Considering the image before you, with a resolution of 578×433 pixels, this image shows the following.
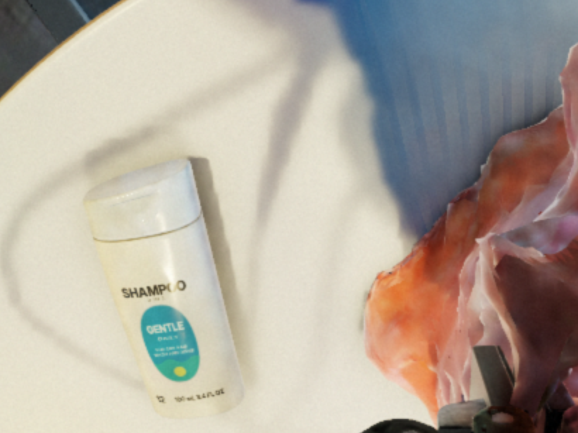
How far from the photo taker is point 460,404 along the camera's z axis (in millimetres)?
134

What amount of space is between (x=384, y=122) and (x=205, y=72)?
0.07 metres

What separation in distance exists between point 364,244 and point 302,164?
4.7cm

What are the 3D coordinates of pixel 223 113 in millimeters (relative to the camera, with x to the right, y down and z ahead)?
(-26, -41, 263)

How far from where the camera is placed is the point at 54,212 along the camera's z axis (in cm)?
27.9

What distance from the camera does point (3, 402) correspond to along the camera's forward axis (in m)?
0.33

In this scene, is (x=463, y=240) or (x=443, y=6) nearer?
(x=443, y=6)

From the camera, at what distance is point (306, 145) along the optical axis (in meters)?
0.27

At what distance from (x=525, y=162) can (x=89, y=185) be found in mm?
179

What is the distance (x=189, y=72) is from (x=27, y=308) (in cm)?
13.7

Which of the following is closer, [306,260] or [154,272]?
[154,272]

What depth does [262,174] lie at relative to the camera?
0.28m

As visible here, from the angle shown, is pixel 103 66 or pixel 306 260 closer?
pixel 103 66

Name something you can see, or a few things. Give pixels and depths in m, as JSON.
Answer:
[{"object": "white shampoo bottle", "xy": [186, 287], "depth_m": 0.265}]

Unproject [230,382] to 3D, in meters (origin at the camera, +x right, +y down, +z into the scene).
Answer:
(-0.027, 0.074, 0.293)

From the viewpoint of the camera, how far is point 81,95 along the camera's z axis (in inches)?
10.13

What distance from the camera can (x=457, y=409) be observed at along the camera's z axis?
5.19 inches

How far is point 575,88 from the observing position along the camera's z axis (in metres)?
0.17
